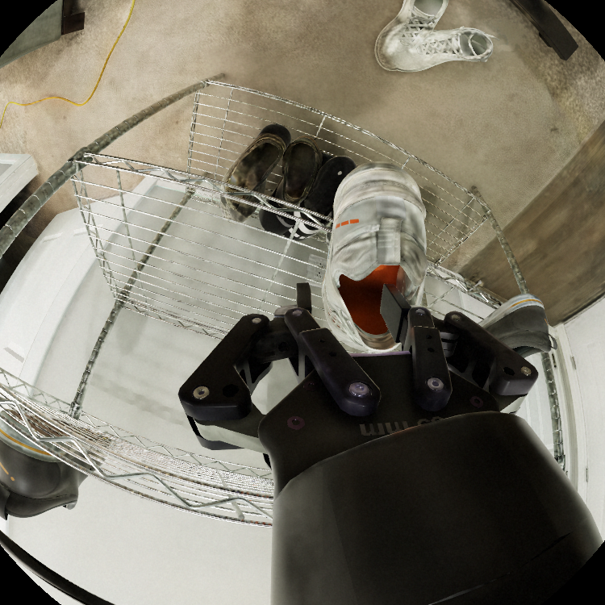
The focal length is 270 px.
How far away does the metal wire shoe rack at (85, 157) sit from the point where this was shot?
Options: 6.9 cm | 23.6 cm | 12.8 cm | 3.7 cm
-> 23.6 cm
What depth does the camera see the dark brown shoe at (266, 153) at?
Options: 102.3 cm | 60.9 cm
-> 60.9 cm
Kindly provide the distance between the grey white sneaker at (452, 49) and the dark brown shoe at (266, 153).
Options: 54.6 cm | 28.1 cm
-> 54.6 cm
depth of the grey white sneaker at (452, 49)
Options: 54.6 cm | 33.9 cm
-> 33.9 cm
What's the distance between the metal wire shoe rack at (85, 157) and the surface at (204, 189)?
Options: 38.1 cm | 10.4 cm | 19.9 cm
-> 19.9 cm
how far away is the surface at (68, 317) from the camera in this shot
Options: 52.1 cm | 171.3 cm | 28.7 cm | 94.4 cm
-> 52.1 cm
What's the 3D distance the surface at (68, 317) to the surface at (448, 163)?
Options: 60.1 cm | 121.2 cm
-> 121.2 cm
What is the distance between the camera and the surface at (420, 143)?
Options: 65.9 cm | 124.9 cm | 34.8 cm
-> 65.9 cm
